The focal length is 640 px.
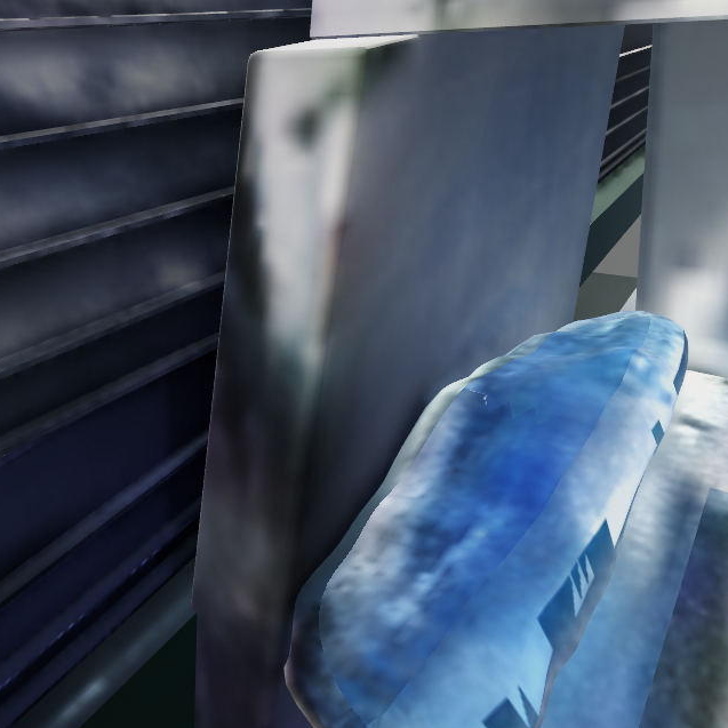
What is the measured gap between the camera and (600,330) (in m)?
0.195

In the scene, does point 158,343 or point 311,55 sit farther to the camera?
point 158,343

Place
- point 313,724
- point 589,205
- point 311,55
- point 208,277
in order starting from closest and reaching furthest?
point 311,55, point 313,724, point 208,277, point 589,205

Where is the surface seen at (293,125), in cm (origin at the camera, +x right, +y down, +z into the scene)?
(-1.2, -4.1, 10.8)

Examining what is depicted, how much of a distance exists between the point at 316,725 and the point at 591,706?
0.236 ft

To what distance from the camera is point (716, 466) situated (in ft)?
0.722

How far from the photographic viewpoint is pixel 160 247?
0.453 feet

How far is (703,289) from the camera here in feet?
0.831

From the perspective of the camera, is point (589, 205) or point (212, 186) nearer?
point (212, 186)

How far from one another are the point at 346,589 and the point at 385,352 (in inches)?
1.82

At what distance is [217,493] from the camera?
13.6 centimetres

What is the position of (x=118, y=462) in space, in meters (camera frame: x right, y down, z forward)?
(-0.049, 0.019, 0.139)

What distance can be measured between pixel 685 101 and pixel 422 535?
0.636 feet

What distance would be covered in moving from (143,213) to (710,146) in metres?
0.207

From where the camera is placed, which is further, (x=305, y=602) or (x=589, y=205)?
(x=589, y=205)

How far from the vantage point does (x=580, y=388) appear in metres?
0.154

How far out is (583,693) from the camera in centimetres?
16.0

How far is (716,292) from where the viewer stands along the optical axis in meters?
0.251

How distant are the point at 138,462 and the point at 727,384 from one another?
0.761ft

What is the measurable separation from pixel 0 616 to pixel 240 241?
78mm

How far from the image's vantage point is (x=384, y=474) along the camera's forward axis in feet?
0.503

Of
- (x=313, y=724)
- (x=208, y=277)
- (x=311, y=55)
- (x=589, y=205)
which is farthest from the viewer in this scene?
(x=589, y=205)

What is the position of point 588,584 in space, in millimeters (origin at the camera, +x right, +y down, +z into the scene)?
(47, 45, 138)
